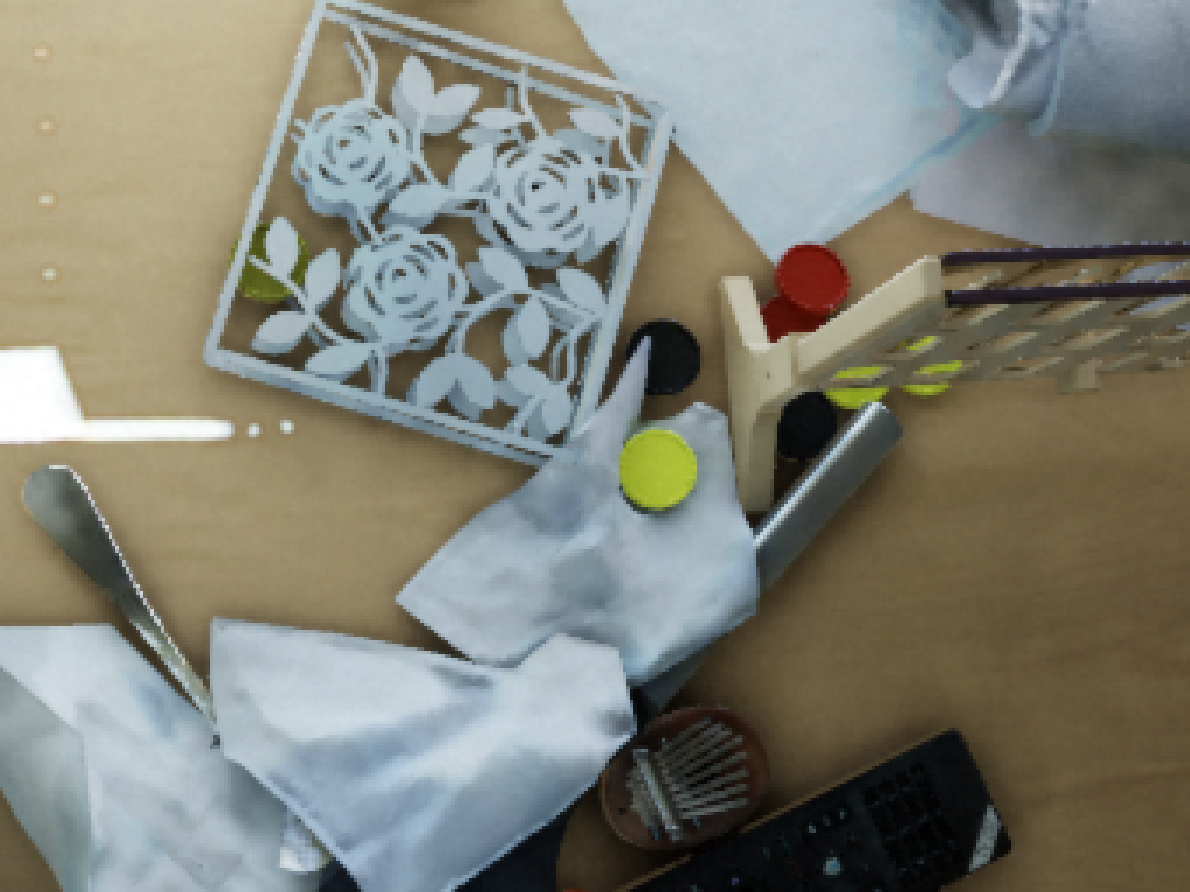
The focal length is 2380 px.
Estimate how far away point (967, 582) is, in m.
1.00
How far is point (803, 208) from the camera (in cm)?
101.4
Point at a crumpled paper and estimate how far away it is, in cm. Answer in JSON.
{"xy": [505, 596], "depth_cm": 94.8}
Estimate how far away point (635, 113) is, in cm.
100.9
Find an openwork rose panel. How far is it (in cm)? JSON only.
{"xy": [320, 278], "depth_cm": 93.3}
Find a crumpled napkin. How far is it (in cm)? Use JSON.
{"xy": [369, 771], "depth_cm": 90.2}
